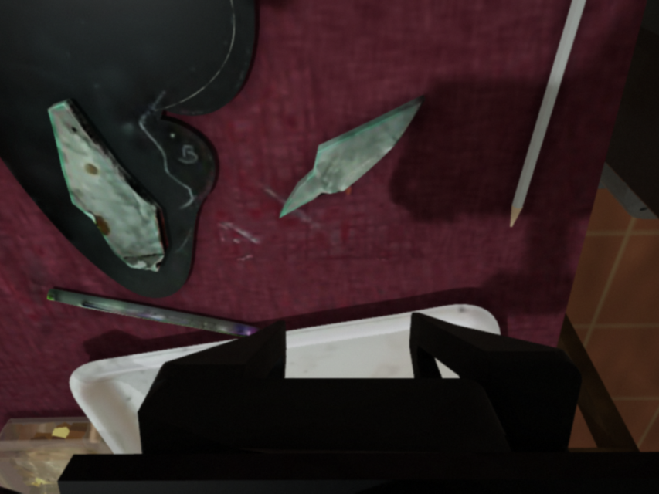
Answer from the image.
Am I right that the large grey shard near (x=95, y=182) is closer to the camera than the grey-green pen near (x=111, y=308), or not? yes
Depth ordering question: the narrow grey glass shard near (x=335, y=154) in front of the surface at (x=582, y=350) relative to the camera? yes
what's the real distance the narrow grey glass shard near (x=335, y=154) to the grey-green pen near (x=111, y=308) Just about 17.9 cm.
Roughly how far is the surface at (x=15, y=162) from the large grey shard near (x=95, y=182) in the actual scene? approx 4.5 cm
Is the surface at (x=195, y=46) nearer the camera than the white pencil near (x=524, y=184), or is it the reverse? The nearer one is the surface at (x=195, y=46).
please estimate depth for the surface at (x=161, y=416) Roughly 9.9 cm.
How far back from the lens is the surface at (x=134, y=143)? It's 26.6 cm away.
